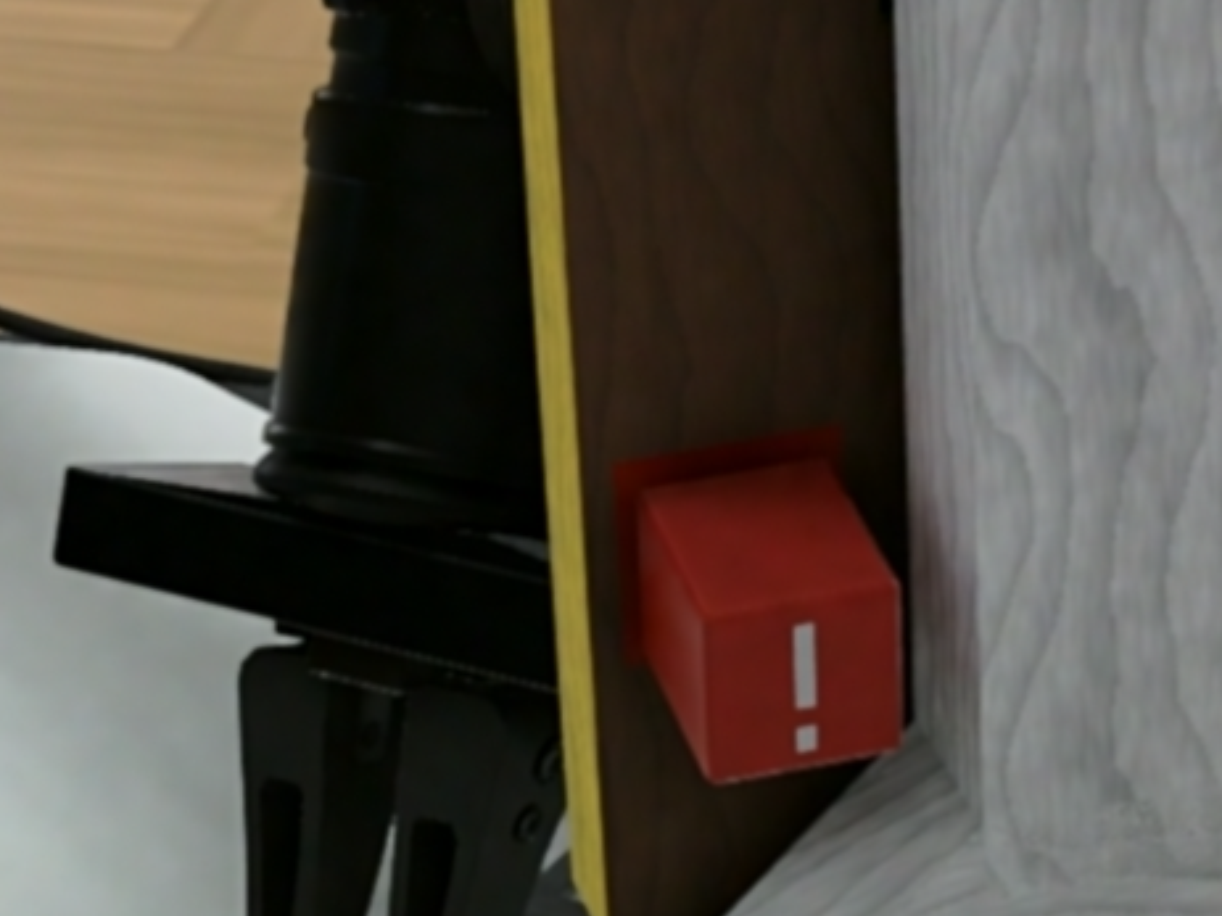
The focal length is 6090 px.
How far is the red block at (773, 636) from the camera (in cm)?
69.0
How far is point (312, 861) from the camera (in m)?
0.90
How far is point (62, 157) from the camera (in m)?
2.87
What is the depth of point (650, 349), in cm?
65.9
